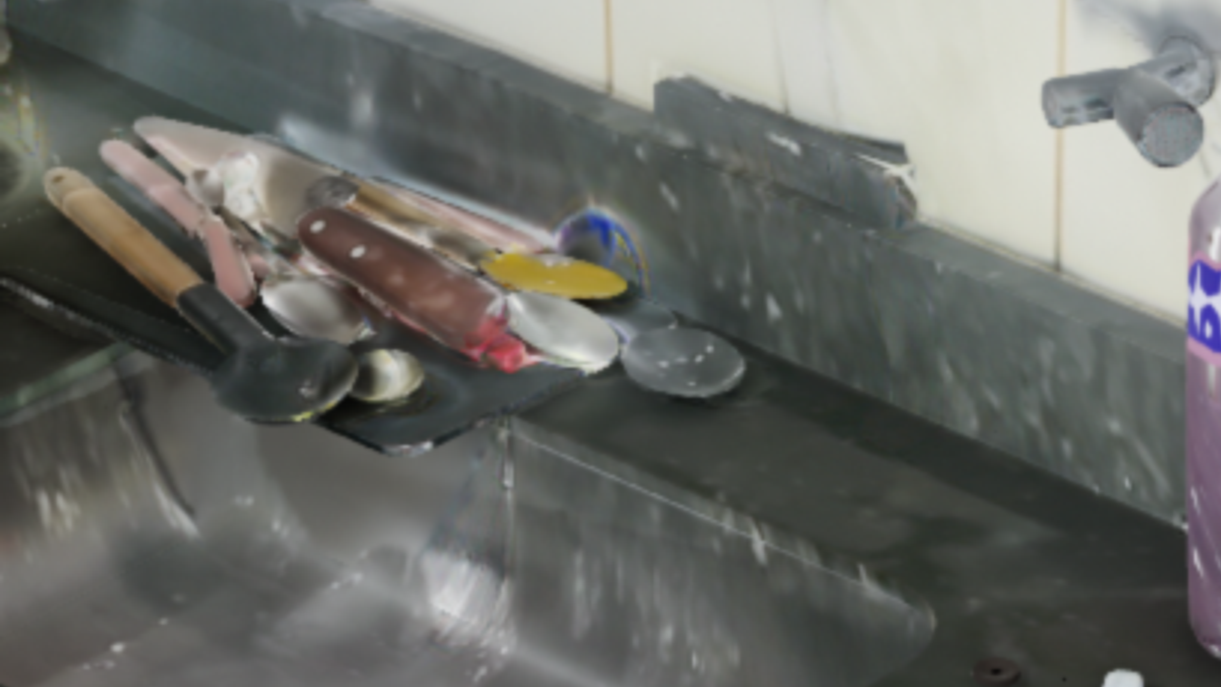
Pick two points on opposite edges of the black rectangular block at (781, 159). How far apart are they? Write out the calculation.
Physical size ≈ 2.8 cm
Opposite edges: (773, 182), (797, 119)
Size in the image = √((797 − 773)² + (182 − 119)²) = 67 px
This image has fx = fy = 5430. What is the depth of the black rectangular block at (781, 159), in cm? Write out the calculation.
Depth = focal length × physical size ÷ size in the image = 5430 × 2.8 ÷ 67 = 226.9 cm
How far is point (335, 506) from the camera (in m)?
2.293
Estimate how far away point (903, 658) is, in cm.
208.6
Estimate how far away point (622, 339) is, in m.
2.247
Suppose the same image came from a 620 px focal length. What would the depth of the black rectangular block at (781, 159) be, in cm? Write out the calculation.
Depth = focal length × physical size ÷ size in the image = 620 × 2.8 ÷ 67 = 25.9 cm
